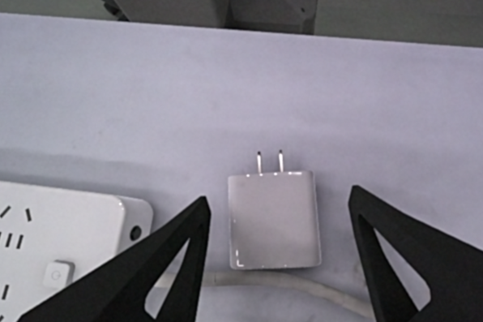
**distance gripper fingertips→the spot at pixel (156,8)?**
406 millimetres.

